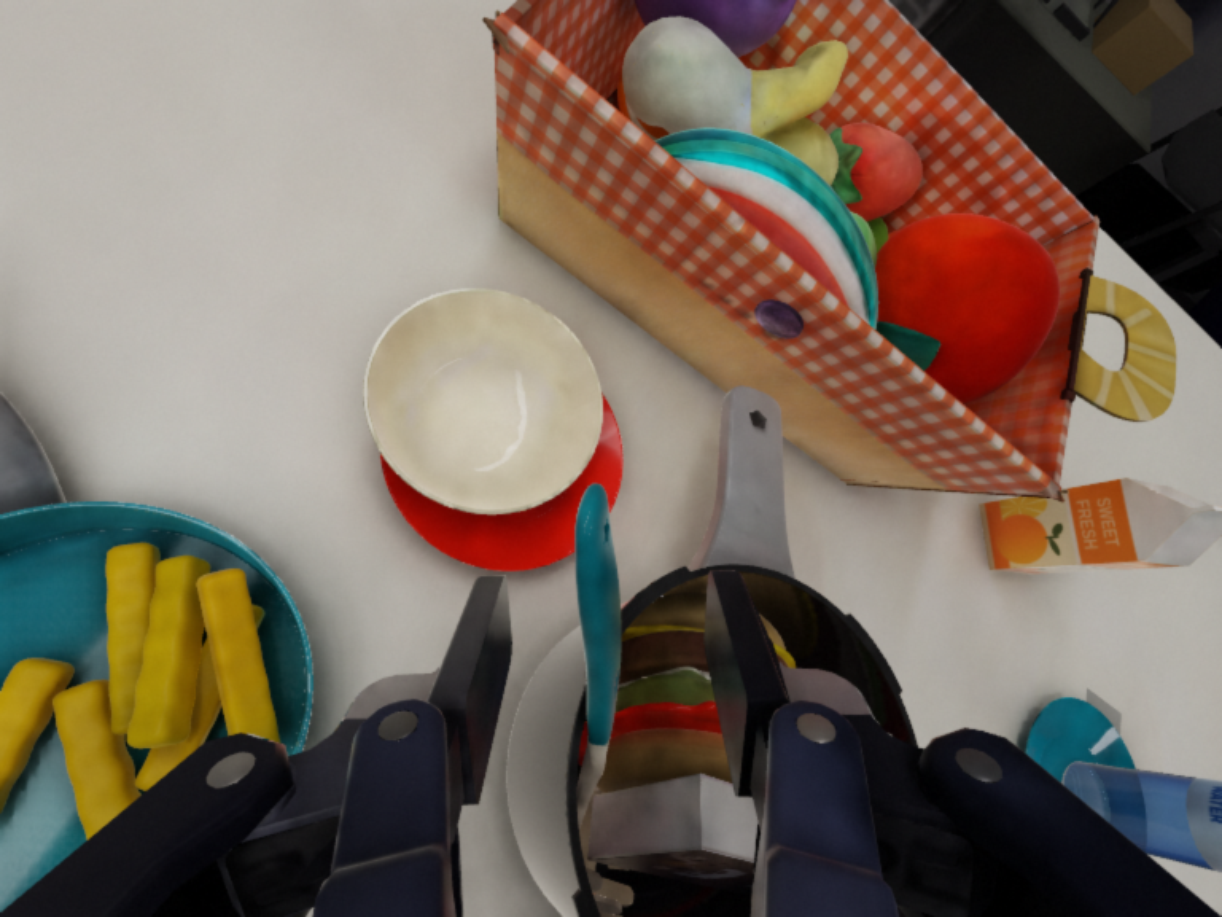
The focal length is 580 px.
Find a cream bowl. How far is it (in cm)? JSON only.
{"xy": [497, 378], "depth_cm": 23.5}
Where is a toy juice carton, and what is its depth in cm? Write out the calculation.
Pixel: (1084, 543)
Edges: (1098, 482), (1103, 569)
Apparent size = √((1103 − 1098)² + (569 − 482)²) = 87 px
Physical size ≈ 4.5 cm
Depth = focal length × physical size / apparent size = 580 × 4.5 / 87 = 30.0 cm
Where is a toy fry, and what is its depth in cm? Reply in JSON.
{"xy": [226, 631], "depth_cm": 16.4}
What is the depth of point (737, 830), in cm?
14.4
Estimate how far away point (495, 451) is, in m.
0.229
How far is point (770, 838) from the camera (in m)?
0.064
